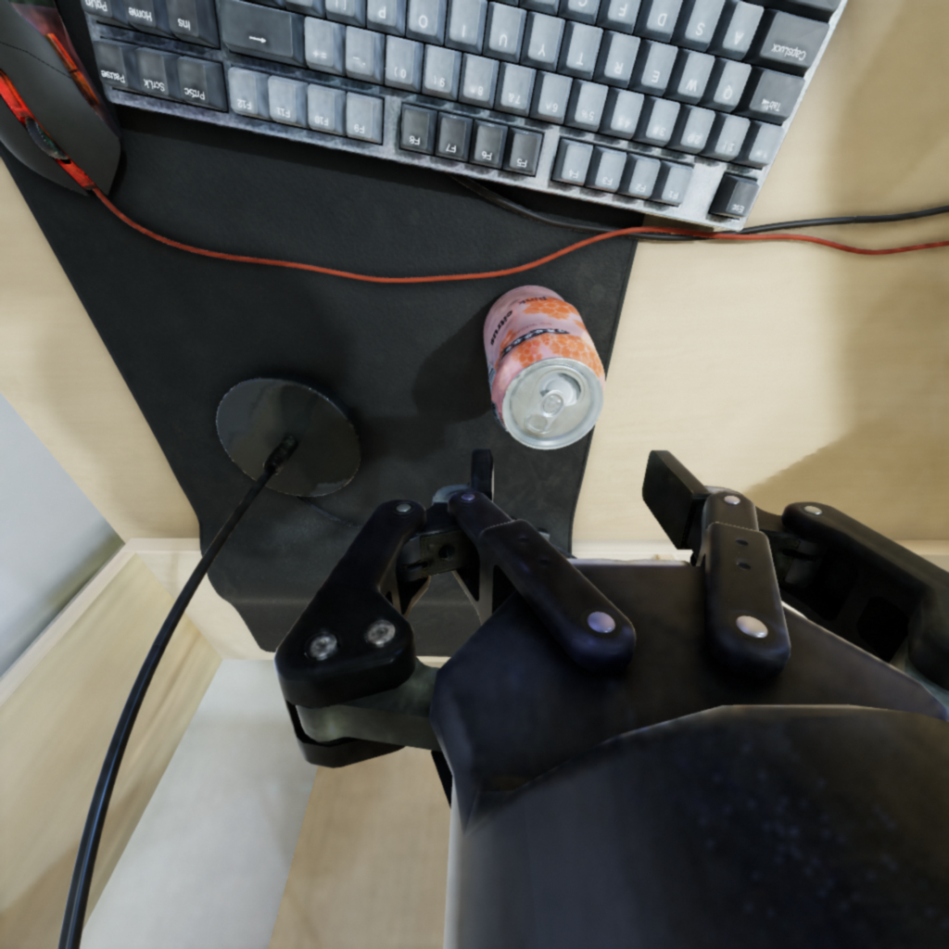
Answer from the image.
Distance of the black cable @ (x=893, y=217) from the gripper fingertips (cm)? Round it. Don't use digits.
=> twenty-nine centimetres
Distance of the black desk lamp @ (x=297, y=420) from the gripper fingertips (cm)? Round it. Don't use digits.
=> twenty-six centimetres
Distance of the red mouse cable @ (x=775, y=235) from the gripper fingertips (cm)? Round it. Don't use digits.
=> twenty-four centimetres
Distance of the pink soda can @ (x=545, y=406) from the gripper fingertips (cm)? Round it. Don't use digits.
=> six centimetres
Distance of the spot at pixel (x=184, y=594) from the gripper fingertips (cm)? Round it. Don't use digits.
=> twenty-two centimetres
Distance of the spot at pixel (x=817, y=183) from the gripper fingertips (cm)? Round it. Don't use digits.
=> twenty-six centimetres
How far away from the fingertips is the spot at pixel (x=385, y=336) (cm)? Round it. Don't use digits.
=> twenty-one centimetres
